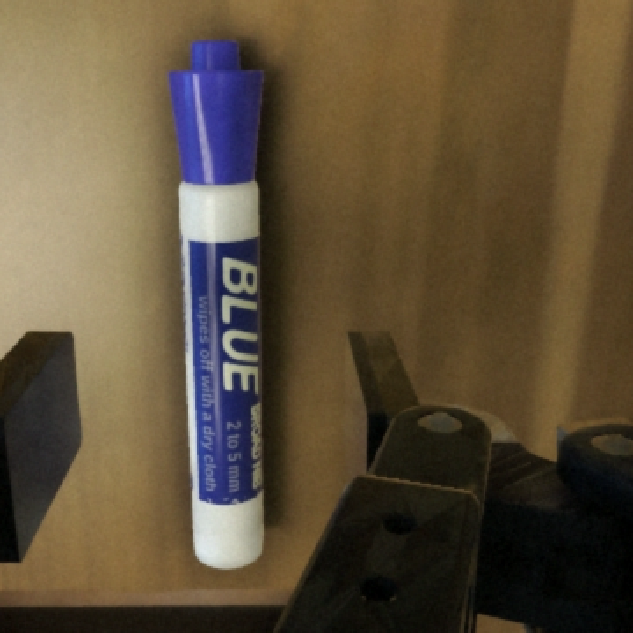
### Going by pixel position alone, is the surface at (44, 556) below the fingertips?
Yes.

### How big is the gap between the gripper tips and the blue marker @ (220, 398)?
The blue marker @ (220, 398) is located 1.4 in from the end effector's fingertips.

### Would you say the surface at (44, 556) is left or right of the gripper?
With the gripper as reference, the surface at (44, 556) sits to the left.

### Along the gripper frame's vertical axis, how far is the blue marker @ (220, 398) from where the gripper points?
In gripper coordinates, the vertical correction needed to align with the blue marker @ (220, 398) is 0.7 in down.

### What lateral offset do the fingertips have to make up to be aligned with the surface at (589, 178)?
The lateral offset of the surface at (589, 178) from the gripper fingertips is 3.3 in to the right.

